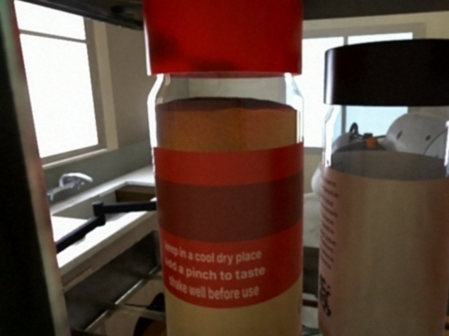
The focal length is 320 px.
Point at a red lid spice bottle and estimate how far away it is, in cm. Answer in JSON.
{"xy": [240, 140], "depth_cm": 7.2}
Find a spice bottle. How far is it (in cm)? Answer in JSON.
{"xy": [399, 210], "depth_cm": 8.5}
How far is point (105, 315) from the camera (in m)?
0.14
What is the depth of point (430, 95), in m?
0.08
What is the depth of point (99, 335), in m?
0.12
